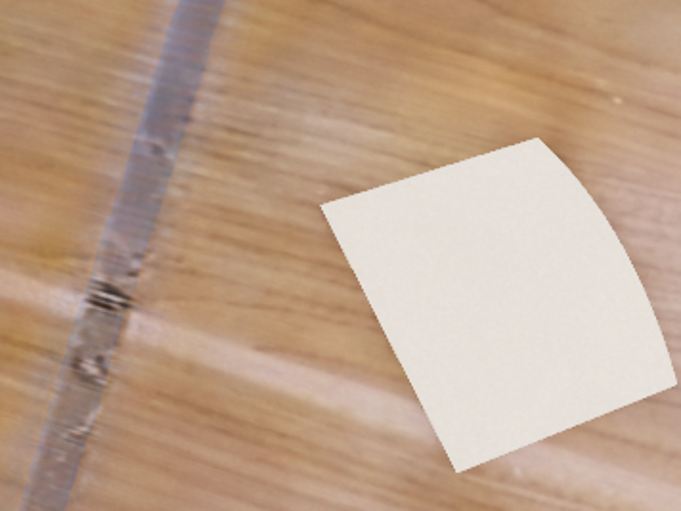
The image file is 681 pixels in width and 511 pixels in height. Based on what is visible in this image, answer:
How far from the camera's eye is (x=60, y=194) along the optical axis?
690 millimetres

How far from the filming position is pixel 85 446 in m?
0.67

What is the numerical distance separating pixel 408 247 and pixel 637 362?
0.309 feet

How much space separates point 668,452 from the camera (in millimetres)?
631

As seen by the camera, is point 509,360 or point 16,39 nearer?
point 509,360

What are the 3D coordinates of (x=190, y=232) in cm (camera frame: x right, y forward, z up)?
(-5.8, 67.7, 0.9)

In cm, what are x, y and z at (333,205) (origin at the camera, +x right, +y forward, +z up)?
(-0.3, 66.5, 1.9)

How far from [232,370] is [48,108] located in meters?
0.13

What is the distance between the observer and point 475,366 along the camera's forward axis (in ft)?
2.12

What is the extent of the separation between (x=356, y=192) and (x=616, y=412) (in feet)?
0.42

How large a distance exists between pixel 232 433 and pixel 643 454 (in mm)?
153

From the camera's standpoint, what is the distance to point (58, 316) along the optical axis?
0.68 m

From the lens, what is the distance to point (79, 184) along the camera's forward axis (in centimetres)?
68.9

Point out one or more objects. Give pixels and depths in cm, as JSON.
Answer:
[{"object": "cream paper square", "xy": [530, 362], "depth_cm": 64.3}]

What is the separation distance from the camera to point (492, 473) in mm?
642

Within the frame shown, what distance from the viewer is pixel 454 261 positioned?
0.65 m
